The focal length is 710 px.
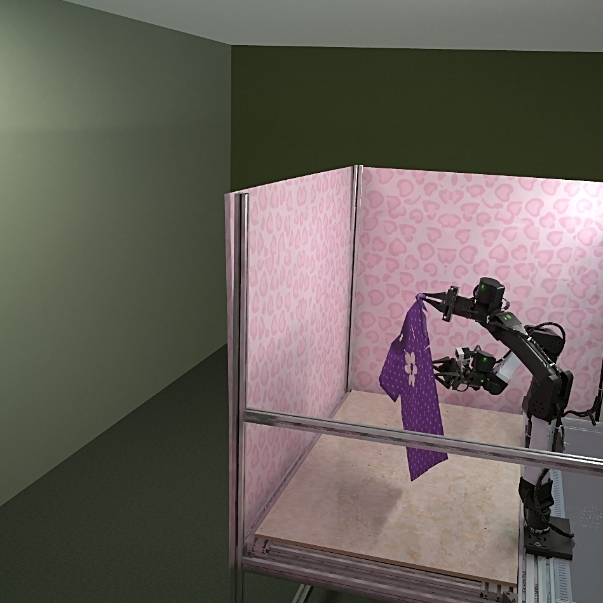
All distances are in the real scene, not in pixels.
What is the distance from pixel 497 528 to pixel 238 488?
2.486 ft

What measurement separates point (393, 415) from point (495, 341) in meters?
0.515

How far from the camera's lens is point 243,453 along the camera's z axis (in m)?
1.844

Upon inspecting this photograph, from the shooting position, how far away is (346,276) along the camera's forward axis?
9.443ft

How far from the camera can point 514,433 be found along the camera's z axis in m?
2.627

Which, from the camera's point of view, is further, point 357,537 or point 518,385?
point 518,385

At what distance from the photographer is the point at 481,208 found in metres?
2.727

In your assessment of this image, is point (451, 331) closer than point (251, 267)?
No

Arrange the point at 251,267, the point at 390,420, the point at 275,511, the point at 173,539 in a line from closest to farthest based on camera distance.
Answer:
the point at 251,267
the point at 275,511
the point at 390,420
the point at 173,539

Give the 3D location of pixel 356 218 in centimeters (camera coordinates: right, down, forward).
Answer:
(22.4, -33.4, 284.1)

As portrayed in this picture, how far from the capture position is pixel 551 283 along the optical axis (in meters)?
2.710

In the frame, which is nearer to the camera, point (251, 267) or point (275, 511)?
point (251, 267)

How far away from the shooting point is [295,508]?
2.101 m

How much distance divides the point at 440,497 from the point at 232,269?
3.281 ft

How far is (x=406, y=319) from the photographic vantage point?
2184mm

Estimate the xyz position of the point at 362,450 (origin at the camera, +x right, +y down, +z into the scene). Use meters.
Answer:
(0.213, 0.519, 2.462)

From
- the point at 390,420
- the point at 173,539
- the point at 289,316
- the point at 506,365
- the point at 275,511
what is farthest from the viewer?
the point at 173,539

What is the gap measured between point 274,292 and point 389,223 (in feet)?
3.014

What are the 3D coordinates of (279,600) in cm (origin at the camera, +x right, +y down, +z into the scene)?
(-8.5, 119.1, 285.7)

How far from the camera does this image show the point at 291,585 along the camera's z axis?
9.661 feet

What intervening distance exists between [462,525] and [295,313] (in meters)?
0.823

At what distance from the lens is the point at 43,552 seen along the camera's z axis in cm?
313.8

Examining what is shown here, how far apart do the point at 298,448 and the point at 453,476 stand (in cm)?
53.4
